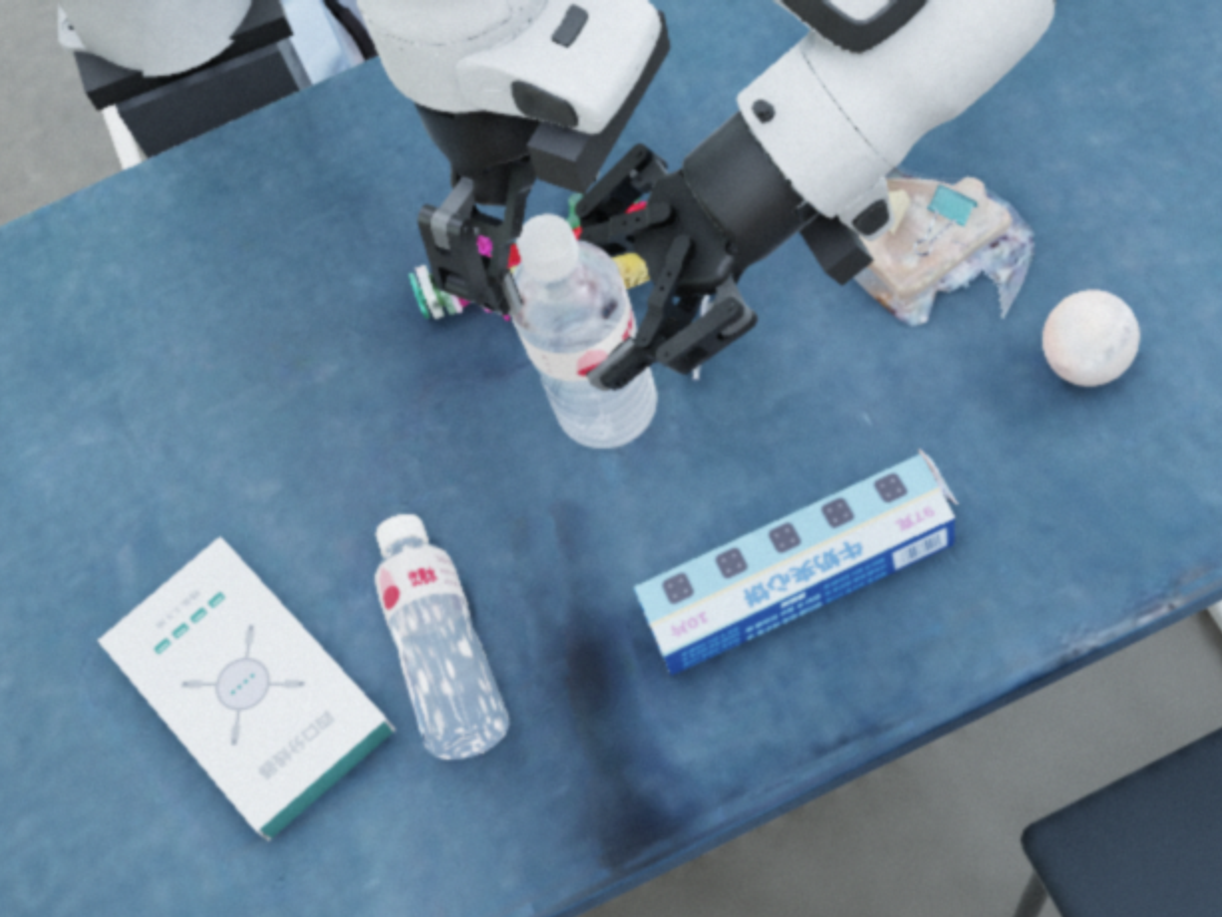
grip width for the blue cookie box at pixel <752, 591> - 6.5 centimeters
the blue cookie box at pixel <752, 591> length - 21.5 centimeters
the white box at pixel <248, 654> est. width - 10.9 centimeters
